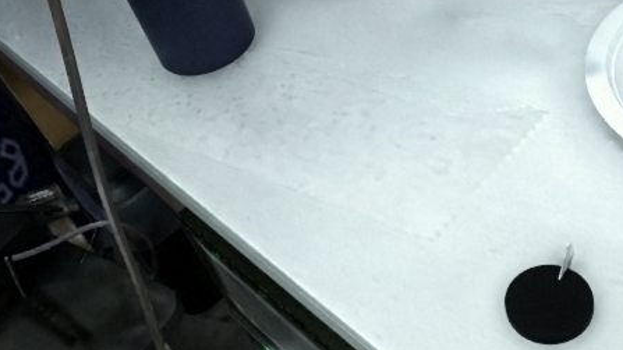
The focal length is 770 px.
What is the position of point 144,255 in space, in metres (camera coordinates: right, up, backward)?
(-0.292, -0.143, -1.388)

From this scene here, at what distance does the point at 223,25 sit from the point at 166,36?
3.8 cm

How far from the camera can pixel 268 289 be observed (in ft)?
1.580

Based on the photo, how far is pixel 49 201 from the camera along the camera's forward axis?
64.5 cm

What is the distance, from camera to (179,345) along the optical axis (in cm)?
151.4

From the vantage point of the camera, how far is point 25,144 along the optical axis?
1550 millimetres

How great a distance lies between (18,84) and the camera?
1.352m

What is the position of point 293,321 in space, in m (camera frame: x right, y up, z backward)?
(-0.010, -0.088, -0.464)

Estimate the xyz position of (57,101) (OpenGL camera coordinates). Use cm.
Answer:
(-27.9, 8.1, -88.6)

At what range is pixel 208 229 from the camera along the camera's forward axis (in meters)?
0.533

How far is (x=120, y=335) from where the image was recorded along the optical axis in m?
0.580

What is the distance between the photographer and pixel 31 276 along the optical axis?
650 millimetres

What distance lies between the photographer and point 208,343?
4.908 ft
